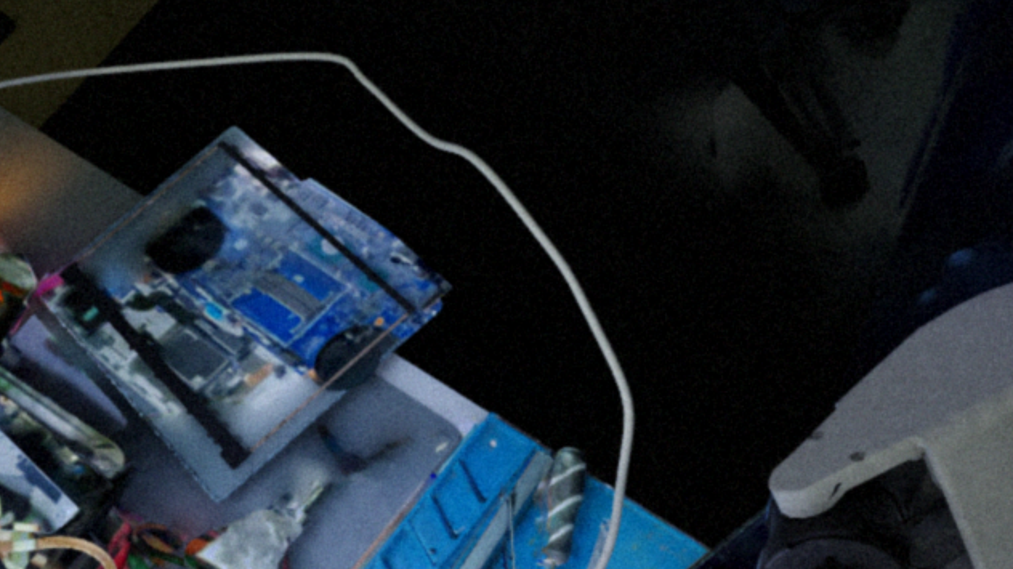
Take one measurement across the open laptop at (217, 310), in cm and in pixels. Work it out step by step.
Physical size ≈ 18.5 cm
Endpoints: (163, 360), (310, 226)
Size in pixels = sqrt((310 - 163)^2 + (360 - 226)^2) = 199 px
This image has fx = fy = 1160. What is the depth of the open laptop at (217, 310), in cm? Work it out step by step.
Depth = focal length * physical size / size in pixels = 1160 * 18.5 / 199 = 107.8 cm
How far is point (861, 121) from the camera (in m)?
1.863
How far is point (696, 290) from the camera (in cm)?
182.3
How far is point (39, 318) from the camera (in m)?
1.166
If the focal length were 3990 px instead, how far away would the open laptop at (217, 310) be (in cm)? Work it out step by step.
Depth = focal length * physical size / size in pixels = 3990 * 18.5 / 199 = 370.9 cm
